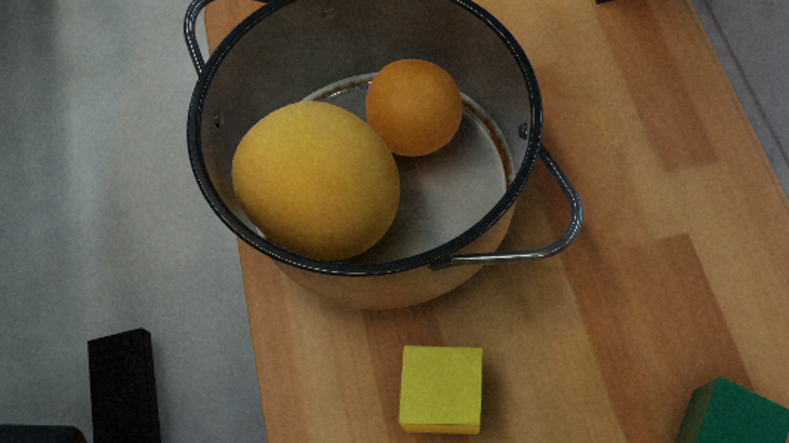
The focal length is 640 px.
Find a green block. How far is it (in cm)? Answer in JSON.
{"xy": [720, 425], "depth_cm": 23.1}
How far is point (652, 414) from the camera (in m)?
0.261
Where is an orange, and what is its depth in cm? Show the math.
Location: (416, 126)
Opposite edges: (365, 107), (461, 107)
Span in pixels = 461 − 365 = 96 px
Physical span ≈ 4.1 cm
Distance = focal length × physical span / span in pixels = 640 × 4.1 / 96 = 27.3 cm
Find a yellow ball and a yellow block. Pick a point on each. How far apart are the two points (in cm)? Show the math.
Yellow ball: at (296, 188), depth ≈ 22.6 cm
Yellow block: at (431, 378), depth ≈ 23.4 cm
Difference across the image ≈ 8.3 cm
Depth difference = 23.4 − 22.6 = 0.8 cm
Total distance = √(difference across the image² + depth difference²) = √(8.3² + 0.8²) = 8.3 cm
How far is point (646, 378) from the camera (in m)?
0.266
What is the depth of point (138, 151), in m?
0.940
